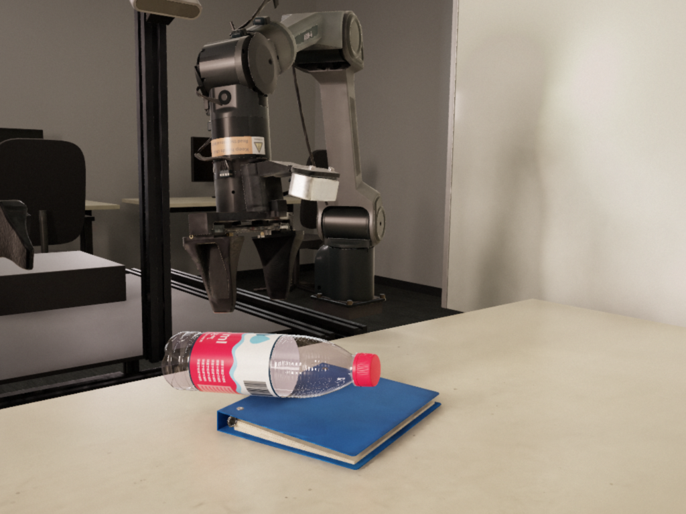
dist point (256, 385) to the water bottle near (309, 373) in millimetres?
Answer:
I get 60 millimeters.
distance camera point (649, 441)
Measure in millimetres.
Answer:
627 millimeters from the camera.
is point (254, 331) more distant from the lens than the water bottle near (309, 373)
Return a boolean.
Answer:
true
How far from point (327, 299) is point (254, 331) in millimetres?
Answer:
About 130 millimeters, straight-line.
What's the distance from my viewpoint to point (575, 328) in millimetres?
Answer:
It's roughly 1069 millimeters from the lens.
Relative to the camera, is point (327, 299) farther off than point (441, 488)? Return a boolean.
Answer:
true
